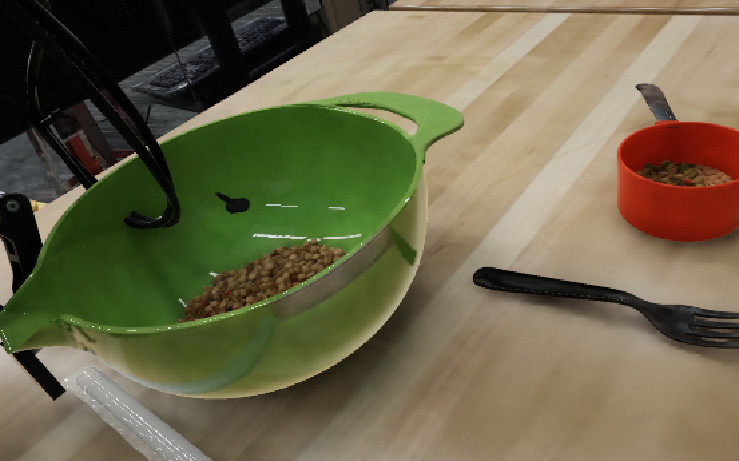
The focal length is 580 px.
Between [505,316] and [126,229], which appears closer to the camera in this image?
[505,316]

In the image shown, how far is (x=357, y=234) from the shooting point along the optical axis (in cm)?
35.6

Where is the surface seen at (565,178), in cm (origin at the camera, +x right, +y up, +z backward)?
(13.3, 3.5, -38.7)

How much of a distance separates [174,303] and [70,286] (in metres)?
0.064

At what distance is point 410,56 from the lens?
0.630m

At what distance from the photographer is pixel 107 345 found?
0.738 feet

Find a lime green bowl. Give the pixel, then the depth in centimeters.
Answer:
(80,302), 28.9 centimeters

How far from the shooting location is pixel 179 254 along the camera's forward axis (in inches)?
14.21

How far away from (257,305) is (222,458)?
0.339 ft

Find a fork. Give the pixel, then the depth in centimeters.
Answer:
(497, 279), 31.8 centimeters

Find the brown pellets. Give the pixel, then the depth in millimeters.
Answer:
(282, 255), 364 millimeters

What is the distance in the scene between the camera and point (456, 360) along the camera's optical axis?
285 millimetres

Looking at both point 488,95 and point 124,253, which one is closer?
point 124,253

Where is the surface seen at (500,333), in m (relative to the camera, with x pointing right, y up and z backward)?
(0.067, -0.053, -0.292)

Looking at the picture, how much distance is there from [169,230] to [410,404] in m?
0.188

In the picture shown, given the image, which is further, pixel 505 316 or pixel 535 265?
pixel 535 265

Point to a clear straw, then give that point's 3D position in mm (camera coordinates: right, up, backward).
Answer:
(171, 449), at (-90, -101, -266)

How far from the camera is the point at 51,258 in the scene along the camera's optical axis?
279 millimetres

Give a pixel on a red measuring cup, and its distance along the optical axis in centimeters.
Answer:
(731, 144), 32.7 centimeters

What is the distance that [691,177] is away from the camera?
33.8 centimetres

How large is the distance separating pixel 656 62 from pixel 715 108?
0.320 ft

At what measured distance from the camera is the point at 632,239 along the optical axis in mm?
324
